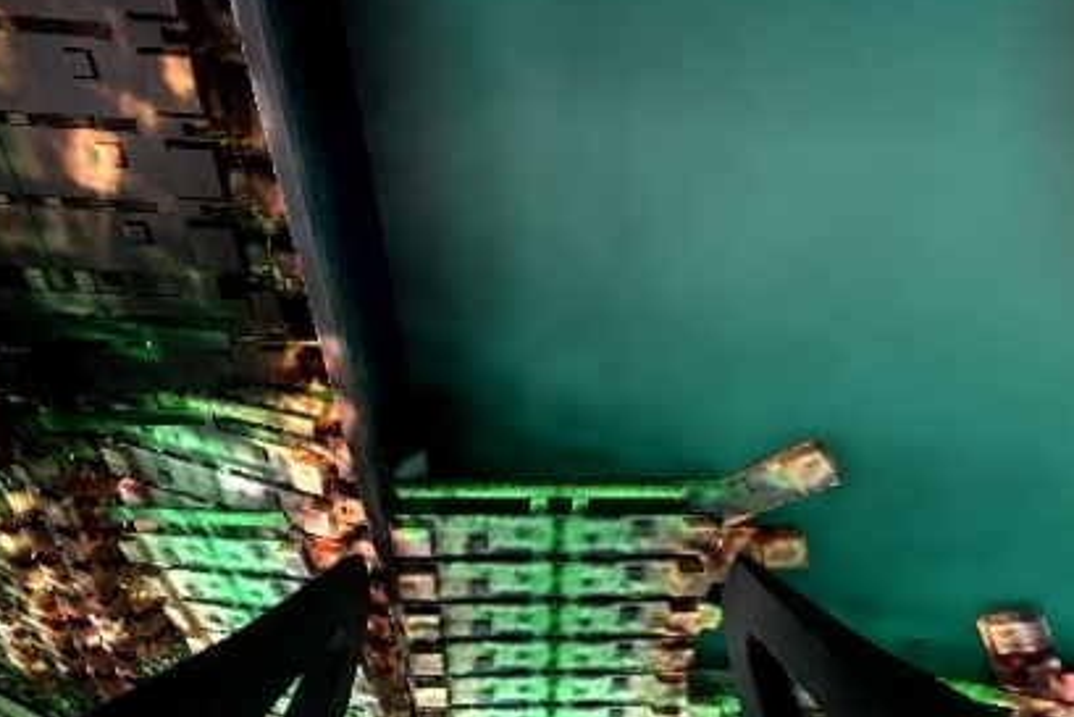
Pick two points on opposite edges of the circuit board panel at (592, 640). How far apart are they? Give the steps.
True span ≈ 6.5 cm
Edges: (412, 640), (697, 640)
Apparent span = 697 − 412 = 285 px
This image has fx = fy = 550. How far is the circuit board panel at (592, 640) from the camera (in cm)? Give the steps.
Distance from the camera = focal length × true span / apparent span = 550 × 6.5 / 285 = 12.5 cm
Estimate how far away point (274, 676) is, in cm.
7.7
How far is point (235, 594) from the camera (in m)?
0.14
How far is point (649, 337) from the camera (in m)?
0.10
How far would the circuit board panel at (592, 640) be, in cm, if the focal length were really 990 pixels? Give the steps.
Distance from the camera = focal length × true span / apparent span = 990 × 6.5 / 285 = 22.6 cm
